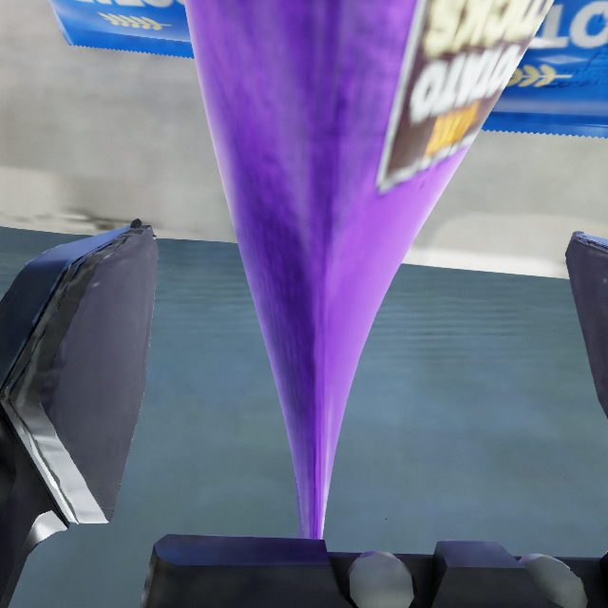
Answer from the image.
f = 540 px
Determine if the end effector, advanced 26 inches along its pointing direction, would still be short of point (x=468, y=253). (Y/N)
N
How far do the arm's fingertips sit from point (x=172, y=166)? In inches, please. No need to be exact.
16 inches away.
How far does point (x=468, y=253) sit to either side of the jaws? In inches, please. No need to be exact.
It comes to 5 inches right.
How should I move, left or right, to get my gripper in line with point (x=153, y=518)?
Looks like left.
